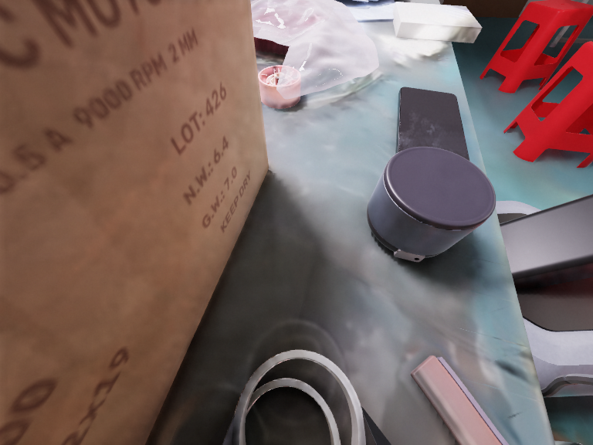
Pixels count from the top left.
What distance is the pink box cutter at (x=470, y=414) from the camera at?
Approx. 123 mm
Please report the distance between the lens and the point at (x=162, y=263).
Approx. 98 mm
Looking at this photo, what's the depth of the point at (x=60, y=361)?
Approx. 64 mm
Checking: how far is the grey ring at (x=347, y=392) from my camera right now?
Approx. 100 mm
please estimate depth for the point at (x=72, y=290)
Approx. 62 mm
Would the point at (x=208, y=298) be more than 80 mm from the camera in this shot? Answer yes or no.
Yes
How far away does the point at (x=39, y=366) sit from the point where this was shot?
Approx. 59 mm
